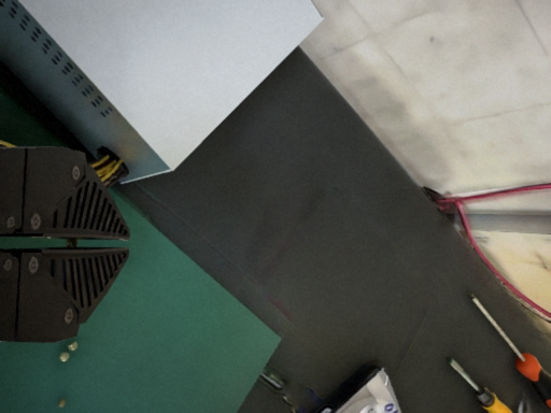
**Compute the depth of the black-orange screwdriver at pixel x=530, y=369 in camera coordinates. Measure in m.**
Close to 0.510 m.

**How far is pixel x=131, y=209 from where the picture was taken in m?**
0.291 m from the camera.

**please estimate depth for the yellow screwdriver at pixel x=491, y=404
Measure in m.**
Maybe 0.473 m.

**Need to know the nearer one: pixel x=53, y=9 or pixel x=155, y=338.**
The closer one is pixel x=53, y=9.

